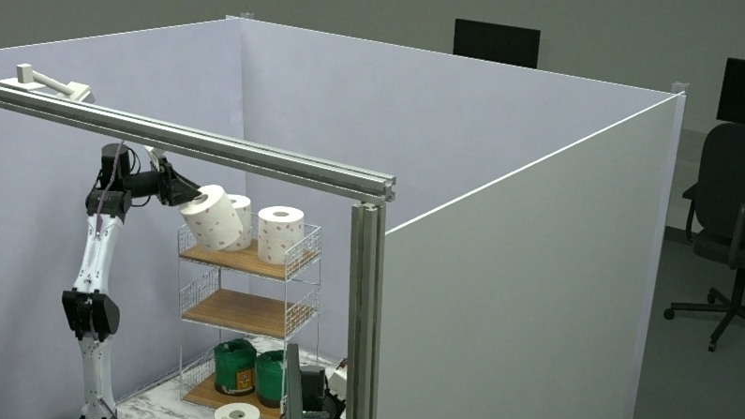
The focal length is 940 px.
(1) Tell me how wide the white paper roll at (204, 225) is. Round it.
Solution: about 0.1 m
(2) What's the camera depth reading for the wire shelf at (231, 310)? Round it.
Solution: about 2.4 m
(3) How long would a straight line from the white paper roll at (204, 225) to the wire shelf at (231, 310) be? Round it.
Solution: about 0.3 m
